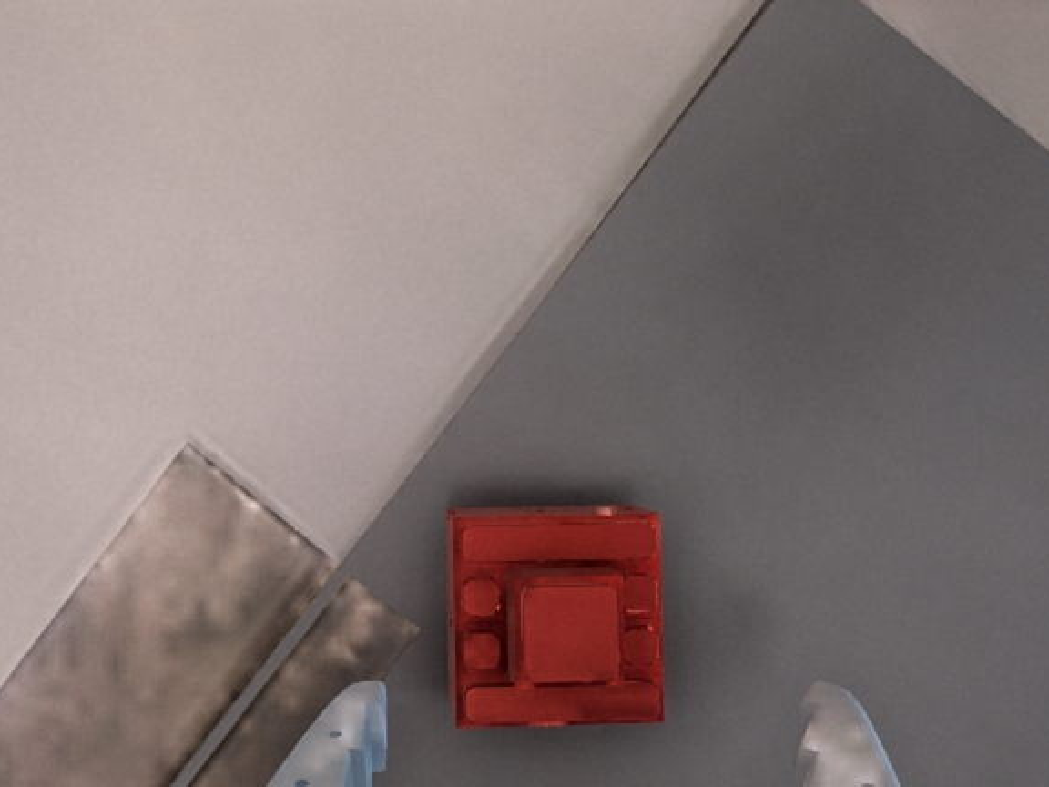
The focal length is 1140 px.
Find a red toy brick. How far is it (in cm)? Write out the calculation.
Pixel: (563, 642)
Opposite edges: (552, 506), (556, 724)
Size in pixels = sqrt((556 - 552)^2 + (724 - 506)^2) = 218 px
Physical size ≈ 3.3 cm
Distance = focal length * physical size / size in pixels = 1140 * 3.3 / 218 = 17.3 cm
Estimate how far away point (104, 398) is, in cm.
19.5
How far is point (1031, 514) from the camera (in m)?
0.199
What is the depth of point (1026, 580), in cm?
19.8
